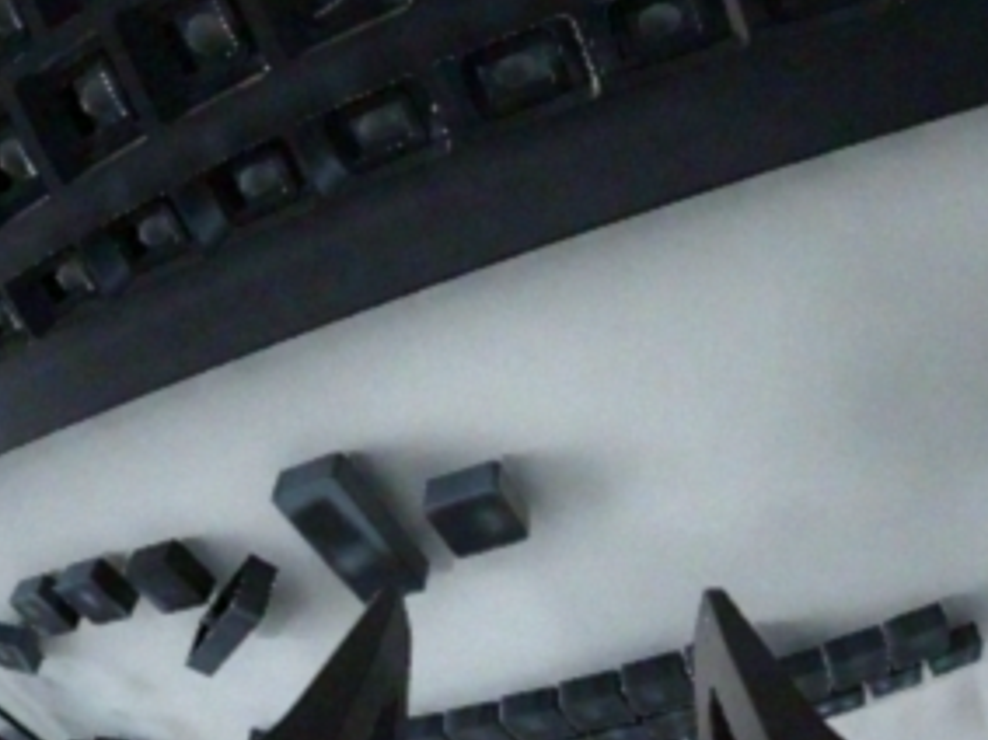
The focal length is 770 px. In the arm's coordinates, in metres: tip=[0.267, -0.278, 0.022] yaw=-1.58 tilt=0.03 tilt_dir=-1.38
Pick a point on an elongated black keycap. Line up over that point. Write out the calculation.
Elongated black keycap: at (329, 483)
Where the gripper would land: (548, 469)
Offset right in the picture: about -0.039 m
Offset up in the picture: about 0.005 m
Picture right, in the arm's axes = (cos(yaw), sin(yaw)) = (cos(-1.58), sin(-1.58)) = (-0.009, -1.000)
Picture up, in the arm's axes = (-sin(yaw), cos(yaw)) = (1.000, -0.009)
Move = offset right * picture right + offset up * picture up = -0.039 * (-0.009, -1.000) + 0.005 * (1.000, -0.009) = (0.005, 0.039) m
New position = tip + move = (0.267, -0.278) + (0.005, 0.039) = (0.272, -0.239) m
Distance to move = sqrt(0.005^2 + 0.039^2) = 0.039 m
Lined up to begin with (within 0.02 m)? 0.039 >= 0.02, so no
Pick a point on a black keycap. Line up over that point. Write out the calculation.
Black keycap: at (469, 514)
Where the gripper would land: (548, 469)
Offset right in the picture: about -0.014 m
Offset up in the picture: about -0.003 m
Picture right, in the arm's axes = (cos(yaw), sin(yaw)) = (cos(-1.58), sin(-1.58)) = (-0.009, -1.000)
Picture up, in the arm's axes = (-sin(yaw), cos(yaw)) = (1.000, -0.009)
Move = offset right * picture right + offset up * picture up = -0.014 * (-0.009, -1.000) + (-0.003) * (1.000, -0.009) = (-0.003, 0.014) m
New position = tip + move = (0.267, -0.278) + (-0.003, 0.014) = (0.264, -0.264) m
Distance to move = sqrt((-0.003)^2 + 0.014^2) = 0.014 m
Lined up to begin with (within 0.02 m)? 0.014 < 0.02, so yes
